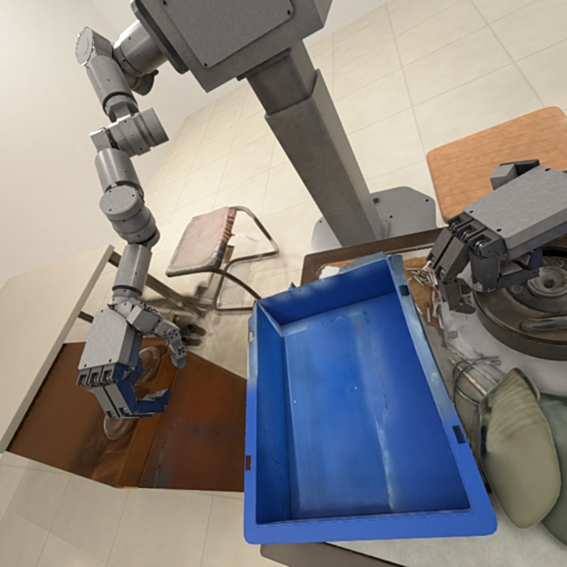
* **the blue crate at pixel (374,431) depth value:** 0.5 m
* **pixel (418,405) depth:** 0.5 m
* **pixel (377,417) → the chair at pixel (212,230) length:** 1.4 m
